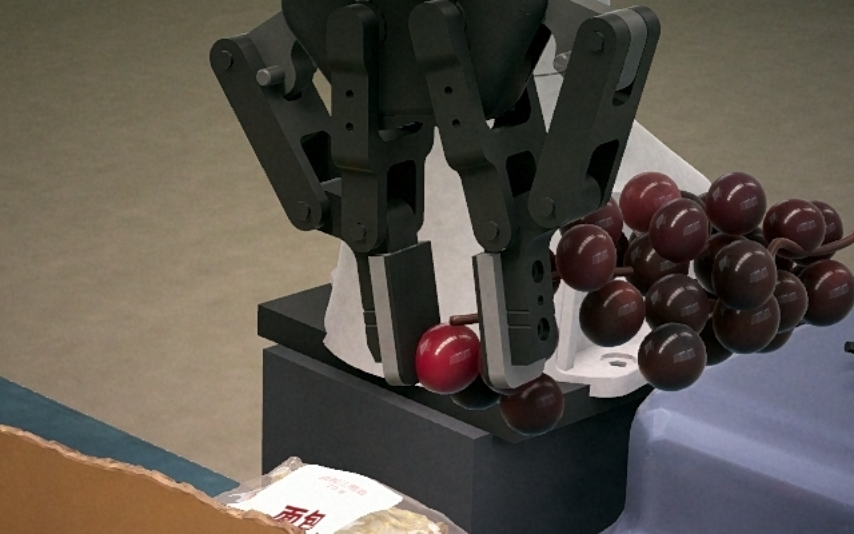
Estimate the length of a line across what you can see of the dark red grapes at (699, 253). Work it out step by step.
Physical span ~ 5.9 cm
Edge pixels: (666, 174), (742, 353)
Span in the image = sqrt((742 - 666)**2 + (353 - 174)**2) = 194 px
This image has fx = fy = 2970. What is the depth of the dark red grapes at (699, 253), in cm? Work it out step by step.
Distance from the camera = focal length * physical span / span in the image = 2970 * 5.9 / 194 = 90.3 cm
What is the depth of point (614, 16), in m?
0.769
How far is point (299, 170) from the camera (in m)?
0.826
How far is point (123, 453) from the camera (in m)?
1.261
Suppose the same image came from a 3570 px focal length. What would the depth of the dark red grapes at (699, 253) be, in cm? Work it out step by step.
Distance from the camera = focal length * physical span / span in the image = 3570 * 5.9 / 194 = 108.6 cm
